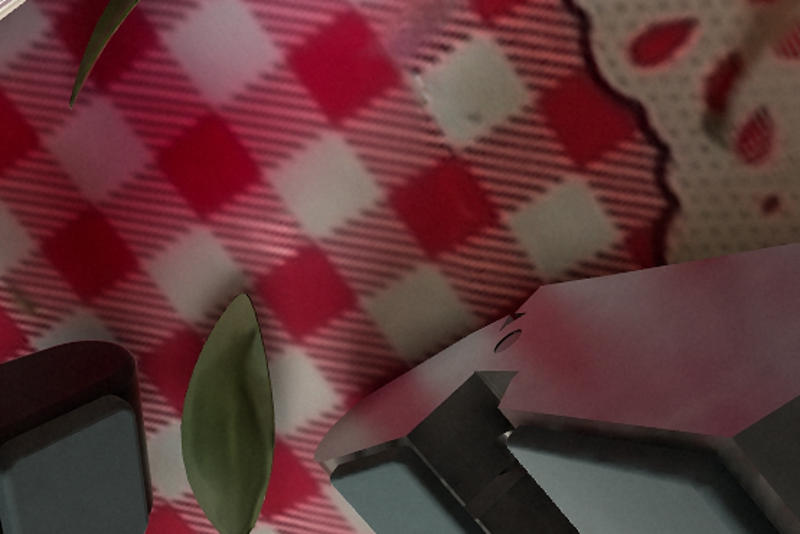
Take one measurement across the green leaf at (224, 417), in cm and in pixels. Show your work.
Physical size ~ 1.3 cm
Opposite edges: (181, 417), (275, 417)
Size in the image = 275 - 181 = 94 px
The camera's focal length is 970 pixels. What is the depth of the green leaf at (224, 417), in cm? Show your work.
Depth = focal length * physical size / size in the image = 970 * 1.3 / 94 = 13.4 cm
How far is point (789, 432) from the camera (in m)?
0.063
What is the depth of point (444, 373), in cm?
12.0
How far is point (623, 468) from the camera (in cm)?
7.5
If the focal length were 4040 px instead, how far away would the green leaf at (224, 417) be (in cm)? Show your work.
Depth = focal length * physical size / size in the image = 4040 * 1.3 / 94 = 55.9 cm
